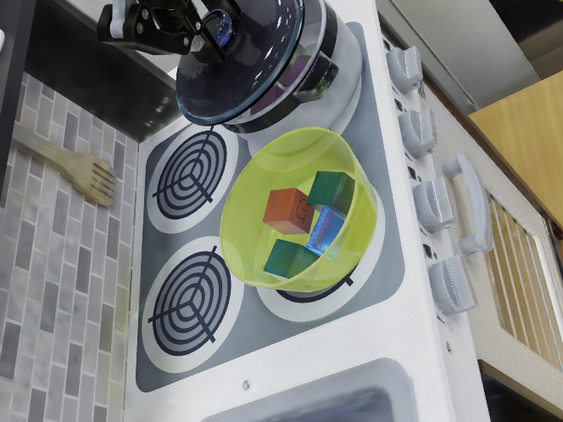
Determine the distance from the hob knob at (405, 68) to the dark round lid at (245, 84).
Around 18.4 cm.
What depth does the camera see the spot at (273, 24) at?
Roughly 48.2 cm from the viewpoint.
Which one's further back, the dark round lid at (245, 84) or the hob knob at (405, 68)?
the hob knob
Quick one: the spot at (141, 12) or the wooden utensil at (92, 186), which is farther out from the camera?
Farther: the wooden utensil at (92, 186)
depth of the spot at (360, 413)
Estimated at 46.1 cm.
Depth estimate for the spot at (283, 233), please.
Around 52.3 cm.
I'd like the distance from the camera to the spot at (539, 321).
That's 71.5 cm.
